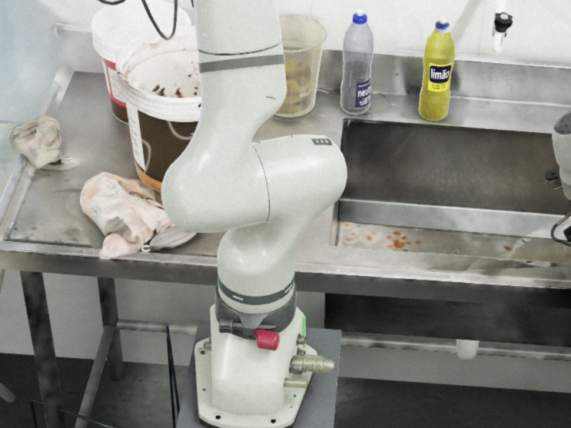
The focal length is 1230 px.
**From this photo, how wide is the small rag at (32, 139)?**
about 0.3ft

